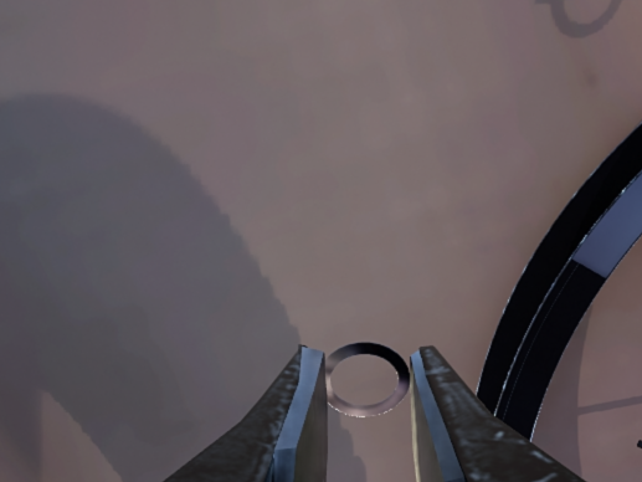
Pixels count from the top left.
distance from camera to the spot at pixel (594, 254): 7.2 inches
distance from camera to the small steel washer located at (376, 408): 5.9 inches
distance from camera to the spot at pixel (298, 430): 3.8 inches
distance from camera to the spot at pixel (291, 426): 3.9 inches
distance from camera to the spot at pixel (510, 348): 8.5 inches
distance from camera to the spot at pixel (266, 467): 3.5 inches
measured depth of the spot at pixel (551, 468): 3.3 inches
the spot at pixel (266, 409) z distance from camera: 4.3 inches
